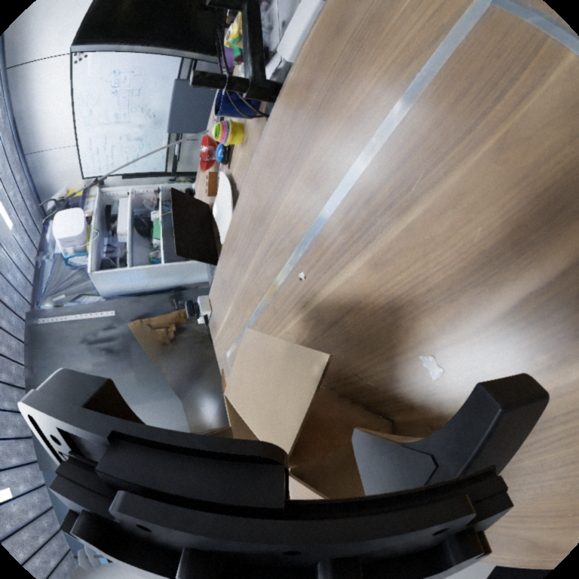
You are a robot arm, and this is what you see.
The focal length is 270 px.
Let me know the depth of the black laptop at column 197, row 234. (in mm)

Estimated at 971 millimetres.

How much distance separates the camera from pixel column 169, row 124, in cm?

Pixel column 169, row 124 sits about 141.7 centimetres away.

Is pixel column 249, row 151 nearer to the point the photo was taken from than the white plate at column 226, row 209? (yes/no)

Yes.

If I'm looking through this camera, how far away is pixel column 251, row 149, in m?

Its depth is about 0.637 metres.

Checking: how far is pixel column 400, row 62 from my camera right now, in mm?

175 millimetres from the camera.

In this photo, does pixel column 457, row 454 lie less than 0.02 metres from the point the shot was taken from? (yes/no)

No.

